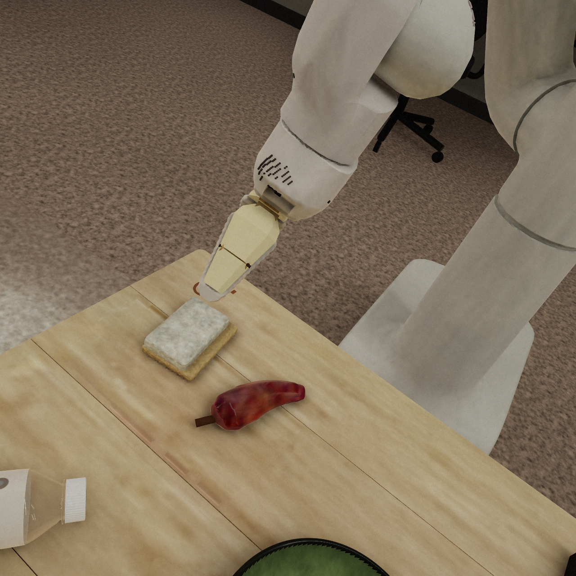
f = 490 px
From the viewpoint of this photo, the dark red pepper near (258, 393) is 59.5 centimetres away.
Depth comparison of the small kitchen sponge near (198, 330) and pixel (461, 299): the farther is pixel (461, 299).
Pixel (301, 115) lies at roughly 39.4 centimetres from the camera.
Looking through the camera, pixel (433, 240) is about 198.1 centimetres away.
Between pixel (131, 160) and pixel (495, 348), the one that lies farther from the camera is pixel (131, 160).
